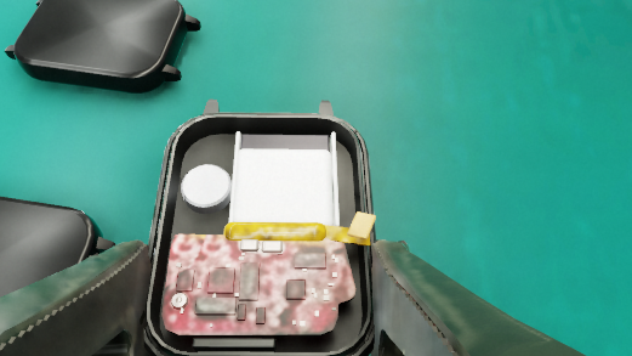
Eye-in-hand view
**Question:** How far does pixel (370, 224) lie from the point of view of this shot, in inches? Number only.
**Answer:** 3.0

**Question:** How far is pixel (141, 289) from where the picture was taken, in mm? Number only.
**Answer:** 69

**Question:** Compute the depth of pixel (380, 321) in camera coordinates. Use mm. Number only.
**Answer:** 65

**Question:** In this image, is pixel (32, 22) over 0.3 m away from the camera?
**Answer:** Nope.

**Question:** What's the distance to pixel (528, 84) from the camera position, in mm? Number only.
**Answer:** 156

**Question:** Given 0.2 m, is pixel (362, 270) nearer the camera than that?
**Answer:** Yep.

